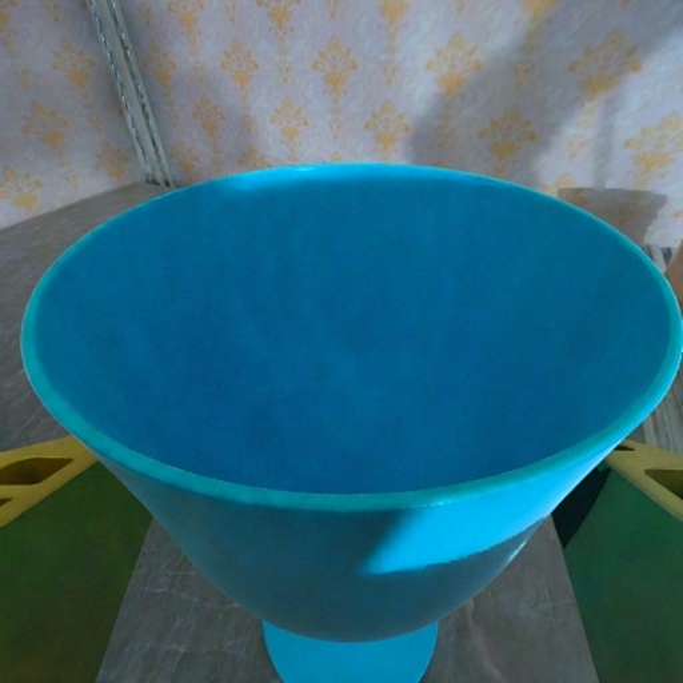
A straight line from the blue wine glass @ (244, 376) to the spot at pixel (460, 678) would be 14.4cm long.
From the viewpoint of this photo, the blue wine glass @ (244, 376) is 10.7cm away.
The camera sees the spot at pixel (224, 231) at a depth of 8.5cm.
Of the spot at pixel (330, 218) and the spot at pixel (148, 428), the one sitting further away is the spot at pixel (330, 218).
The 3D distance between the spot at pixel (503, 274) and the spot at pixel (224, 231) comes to 6.3cm.
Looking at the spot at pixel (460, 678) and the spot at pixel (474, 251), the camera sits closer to the spot at pixel (474, 251).
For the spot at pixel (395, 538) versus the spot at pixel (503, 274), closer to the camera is the spot at pixel (395, 538).
